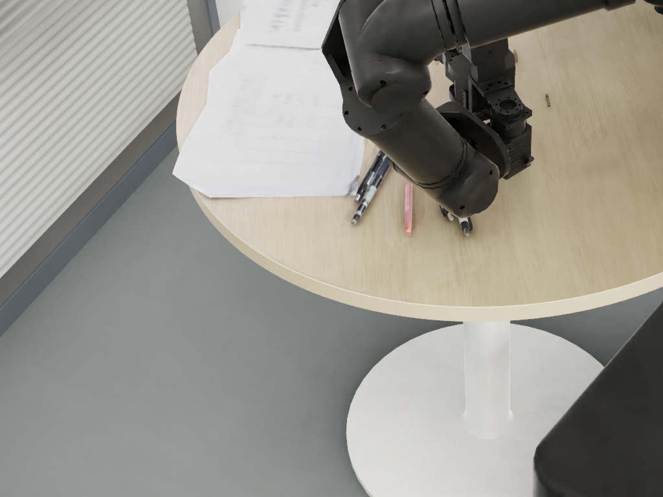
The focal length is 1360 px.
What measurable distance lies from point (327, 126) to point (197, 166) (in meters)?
0.187

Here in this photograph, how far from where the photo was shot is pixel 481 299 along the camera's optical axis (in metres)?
1.596

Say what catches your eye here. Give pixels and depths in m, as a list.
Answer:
- pink pen (408, 219): 1.697 m
- dark pen (371, 191): 1.740 m

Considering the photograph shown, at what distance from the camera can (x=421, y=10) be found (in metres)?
1.308

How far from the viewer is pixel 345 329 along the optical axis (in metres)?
2.624

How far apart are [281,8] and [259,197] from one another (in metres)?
0.437

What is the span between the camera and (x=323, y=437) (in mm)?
2431

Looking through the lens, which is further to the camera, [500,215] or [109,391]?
[109,391]

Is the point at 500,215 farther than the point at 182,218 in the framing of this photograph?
No

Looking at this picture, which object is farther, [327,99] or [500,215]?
[327,99]

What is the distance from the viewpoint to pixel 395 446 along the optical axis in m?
2.367

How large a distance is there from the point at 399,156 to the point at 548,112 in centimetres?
42.7

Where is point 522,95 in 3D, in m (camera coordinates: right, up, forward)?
(0.264, 0.211, 1.877)

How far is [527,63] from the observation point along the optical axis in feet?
6.334

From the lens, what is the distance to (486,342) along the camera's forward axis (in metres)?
2.195

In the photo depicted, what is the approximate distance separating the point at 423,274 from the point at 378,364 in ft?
2.964

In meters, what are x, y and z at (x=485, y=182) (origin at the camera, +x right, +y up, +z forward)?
(0.177, 0.076, 1.559)

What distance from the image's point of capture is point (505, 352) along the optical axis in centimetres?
223.0
